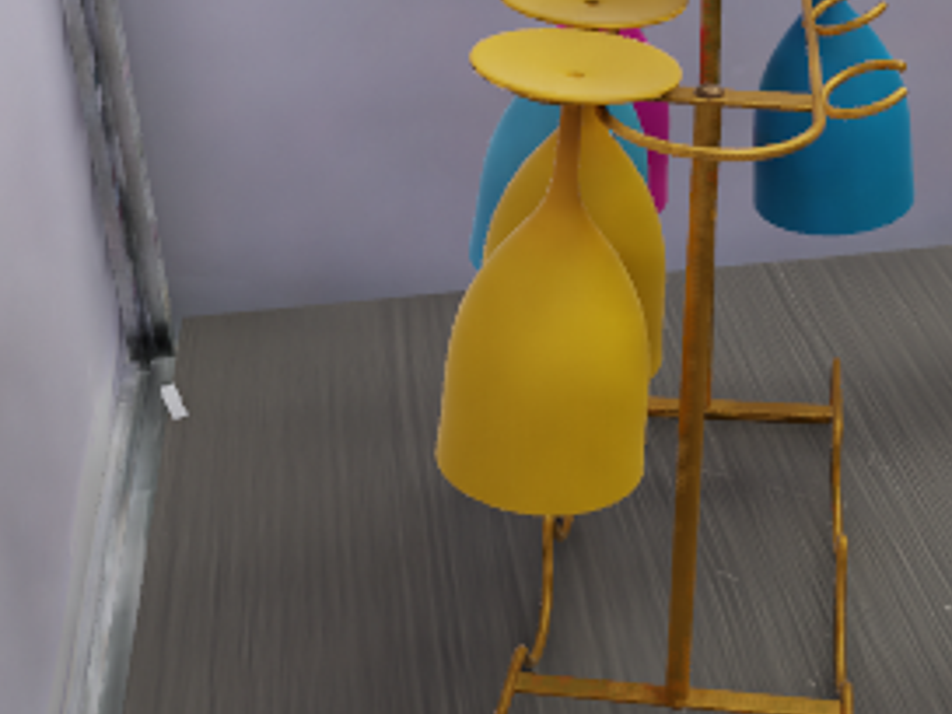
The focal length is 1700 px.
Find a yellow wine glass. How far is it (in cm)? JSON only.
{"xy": [568, 337], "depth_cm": 61.8}
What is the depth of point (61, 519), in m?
0.904
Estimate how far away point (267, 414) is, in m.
1.041
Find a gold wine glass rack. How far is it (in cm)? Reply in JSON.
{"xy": [841, 708], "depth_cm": 73.3}
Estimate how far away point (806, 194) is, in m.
0.841
